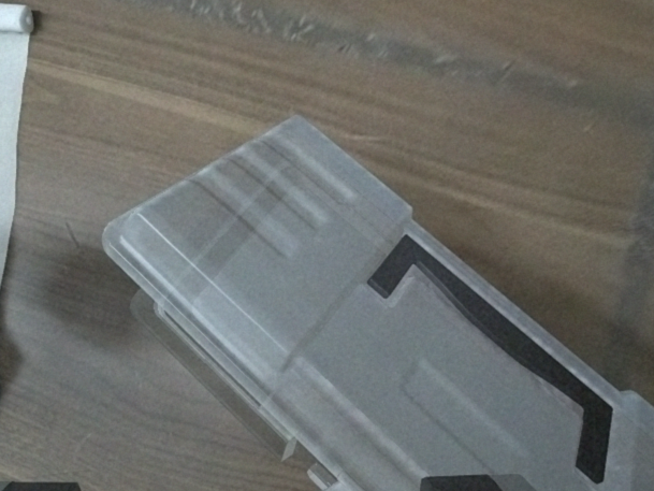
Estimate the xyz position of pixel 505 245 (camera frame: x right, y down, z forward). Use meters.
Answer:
(0.118, -0.001, 0.383)

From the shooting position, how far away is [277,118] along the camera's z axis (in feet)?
1.28

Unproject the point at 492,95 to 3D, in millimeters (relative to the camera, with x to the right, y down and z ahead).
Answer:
(115, -108, 392)

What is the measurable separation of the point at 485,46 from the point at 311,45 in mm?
125

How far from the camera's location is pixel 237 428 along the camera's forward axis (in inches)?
14.52

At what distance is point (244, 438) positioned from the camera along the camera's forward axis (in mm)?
368

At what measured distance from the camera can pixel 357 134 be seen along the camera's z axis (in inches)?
15.29

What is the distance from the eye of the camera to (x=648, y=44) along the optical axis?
1.302 feet

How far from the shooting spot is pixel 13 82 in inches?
15.27

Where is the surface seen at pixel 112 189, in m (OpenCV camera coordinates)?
(-0.160, -0.042, 0.383)

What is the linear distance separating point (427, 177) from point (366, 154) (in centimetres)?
4.6

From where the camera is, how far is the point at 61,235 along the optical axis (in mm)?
379

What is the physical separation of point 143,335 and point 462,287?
226mm

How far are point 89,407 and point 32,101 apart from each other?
0.23 meters

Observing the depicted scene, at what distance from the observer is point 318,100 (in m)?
0.39

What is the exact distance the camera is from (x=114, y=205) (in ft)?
1.25
